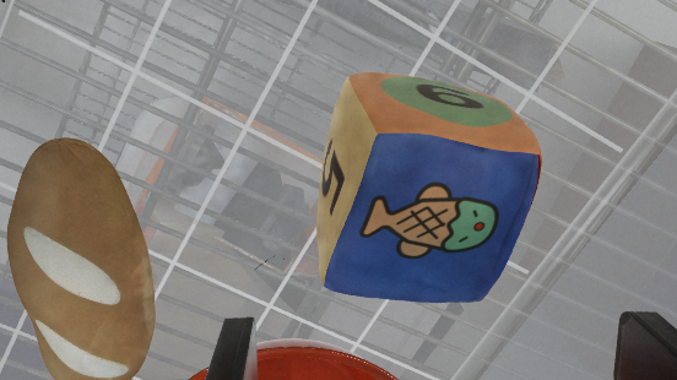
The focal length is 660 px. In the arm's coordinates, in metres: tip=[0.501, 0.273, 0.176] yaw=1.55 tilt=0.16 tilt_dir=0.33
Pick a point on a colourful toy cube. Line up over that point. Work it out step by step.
Colourful toy cube: at (445, 229)
Where the gripper would land: (378, 191)
Error right in the picture: about 0.028 m
Error up in the picture: about -0.019 m
Picture right, in the arm's axes = (cos(yaw), sin(yaw)) = (cos(1.55), sin(1.55)) = (0.021, 1.000)
Picture up, in the arm's axes = (-sin(yaw), cos(yaw)) = (-1.000, 0.021)
Move = error right * picture right + error up * picture up = 0.028 * (0.021, 1.000) + (-0.019) * (-1.000, 0.021) = (0.020, 0.028) m
Goal = tip + move = (0.501, 0.273) + (0.020, 0.028) = (0.521, 0.301) m
Length of the move = sqrt(0.020^2 + 0.028^2) = 0.034 m
Lined up before moving (within 0.02 m)? 0.034 >= 0.02, so no
